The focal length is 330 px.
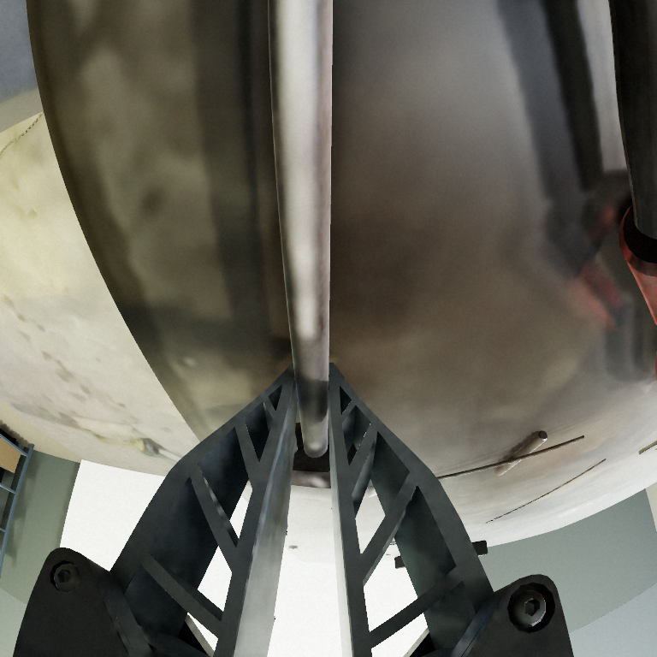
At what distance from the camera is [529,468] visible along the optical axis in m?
0.193

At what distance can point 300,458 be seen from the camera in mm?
95

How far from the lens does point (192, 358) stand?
0.096 meters

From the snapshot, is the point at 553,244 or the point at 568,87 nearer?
the point at 568,87

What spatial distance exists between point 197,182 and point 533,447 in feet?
0.598

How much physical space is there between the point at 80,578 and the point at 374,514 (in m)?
0.292

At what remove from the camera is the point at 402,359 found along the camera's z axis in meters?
0.096

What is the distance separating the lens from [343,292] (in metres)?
0.077

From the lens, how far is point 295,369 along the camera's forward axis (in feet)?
0.218

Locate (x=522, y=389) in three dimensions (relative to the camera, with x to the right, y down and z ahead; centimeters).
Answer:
(7.3, 2.3, 11.1)

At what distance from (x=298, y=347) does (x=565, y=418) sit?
0.495ft

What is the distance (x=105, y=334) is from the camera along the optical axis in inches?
54.43

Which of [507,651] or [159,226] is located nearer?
[507,651]

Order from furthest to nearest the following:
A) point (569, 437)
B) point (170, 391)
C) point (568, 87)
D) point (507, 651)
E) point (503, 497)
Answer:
point (503, 497) → point (569, 437) → point (170, 391) → point (568, 87) → point (507, 651)

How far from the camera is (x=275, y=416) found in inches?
2.37

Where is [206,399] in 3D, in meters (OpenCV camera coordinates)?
(-0.044, 0.026, 0.114)

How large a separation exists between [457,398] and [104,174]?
0.124 meters

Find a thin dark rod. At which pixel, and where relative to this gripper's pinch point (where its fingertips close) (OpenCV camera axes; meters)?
[559, 446], offset (0.125, 0.046, 0.052)
